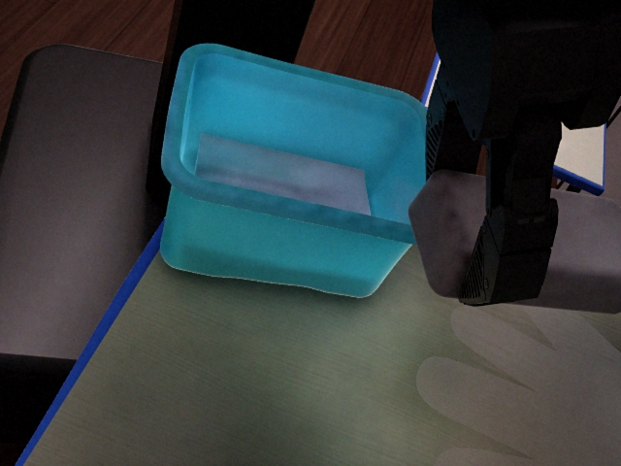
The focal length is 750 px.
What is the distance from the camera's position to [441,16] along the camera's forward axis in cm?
33.1

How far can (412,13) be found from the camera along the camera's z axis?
2247 millimetres

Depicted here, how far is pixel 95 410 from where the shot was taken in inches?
18.04

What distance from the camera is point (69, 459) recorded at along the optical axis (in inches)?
17.13

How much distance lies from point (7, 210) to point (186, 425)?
25.73 inches

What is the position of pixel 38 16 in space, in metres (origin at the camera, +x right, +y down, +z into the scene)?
(-0.635, -0.503, 1.741)

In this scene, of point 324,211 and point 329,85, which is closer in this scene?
point 324,211

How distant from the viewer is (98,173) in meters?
1.098

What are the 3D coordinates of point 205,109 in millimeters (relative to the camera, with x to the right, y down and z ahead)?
(-81, -96, 577)

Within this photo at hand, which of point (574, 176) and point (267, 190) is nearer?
point (267, 190)

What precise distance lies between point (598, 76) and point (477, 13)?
5.1 cm

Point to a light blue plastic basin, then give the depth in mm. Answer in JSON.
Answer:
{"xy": [299, 108], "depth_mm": 579}

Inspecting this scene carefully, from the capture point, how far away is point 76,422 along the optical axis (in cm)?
45.0

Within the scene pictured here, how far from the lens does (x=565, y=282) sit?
0.417 metres

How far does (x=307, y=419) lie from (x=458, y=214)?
0.183 meters

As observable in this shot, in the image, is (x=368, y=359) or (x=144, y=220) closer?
(x=368, y=359)

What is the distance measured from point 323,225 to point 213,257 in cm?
8.9

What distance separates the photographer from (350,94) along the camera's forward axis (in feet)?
1.871
